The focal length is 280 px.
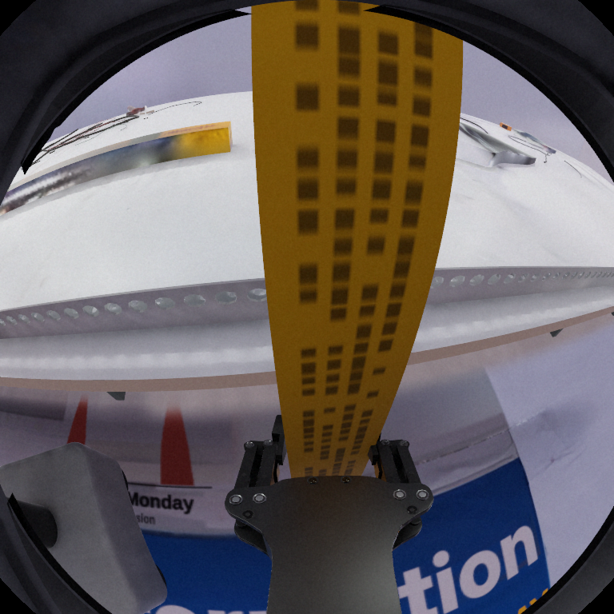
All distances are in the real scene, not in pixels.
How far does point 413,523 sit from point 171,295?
0.581ft

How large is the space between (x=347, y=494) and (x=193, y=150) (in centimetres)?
47.2

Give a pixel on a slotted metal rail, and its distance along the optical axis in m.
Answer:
[73, 324], 0.156 m

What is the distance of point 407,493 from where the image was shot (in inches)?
3.87

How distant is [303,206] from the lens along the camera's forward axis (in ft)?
0.200

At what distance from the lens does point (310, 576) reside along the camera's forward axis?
0.064m

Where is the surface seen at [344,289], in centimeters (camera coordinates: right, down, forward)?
(1.0, -0.5, 7.6)

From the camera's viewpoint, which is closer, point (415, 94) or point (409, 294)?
point (415, 94)

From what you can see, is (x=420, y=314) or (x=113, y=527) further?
(x=113, y=527)

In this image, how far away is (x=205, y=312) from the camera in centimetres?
16.9

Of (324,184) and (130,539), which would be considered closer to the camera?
(324,184)

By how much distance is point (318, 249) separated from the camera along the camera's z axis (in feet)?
0.223

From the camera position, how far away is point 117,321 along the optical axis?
162 mm

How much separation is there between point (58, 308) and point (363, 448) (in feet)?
0.710

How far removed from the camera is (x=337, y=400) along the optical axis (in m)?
0.107

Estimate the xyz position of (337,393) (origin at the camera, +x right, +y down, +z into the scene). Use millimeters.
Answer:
(12, 33, 104)

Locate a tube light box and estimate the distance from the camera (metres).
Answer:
[66, 174], 0.334 metres

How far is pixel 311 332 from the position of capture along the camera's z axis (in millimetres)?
83
